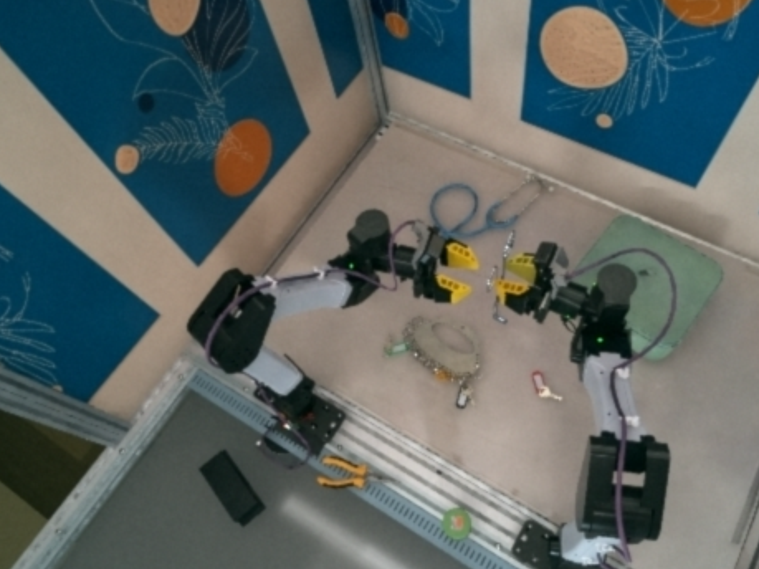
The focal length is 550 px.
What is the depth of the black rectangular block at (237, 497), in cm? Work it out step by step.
Physical span ≈ 14.8 cm
Edges: (210, 458), (253, 519)
Span in pixels = √((253 − 210)² + (519 − 458)²) = 75 px
Depth = focal length × physical span ÷ span in pixels = 550 × 14.8 ÷ 75 = 108.5 cm
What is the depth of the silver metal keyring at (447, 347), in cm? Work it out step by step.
Physical span ≈ 15.9 cm
Edges: (418, 327), (476, 368)
Span in pixels = √((476 − 418)² + (368 − 327)²) = 71 px
Depth = focal length × physical span ÷ span in pixels = 550 × 15.9 ÷ 71 = 123.2 cm
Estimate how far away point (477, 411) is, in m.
1.138
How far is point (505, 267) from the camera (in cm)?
92.1
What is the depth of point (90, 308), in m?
0.974
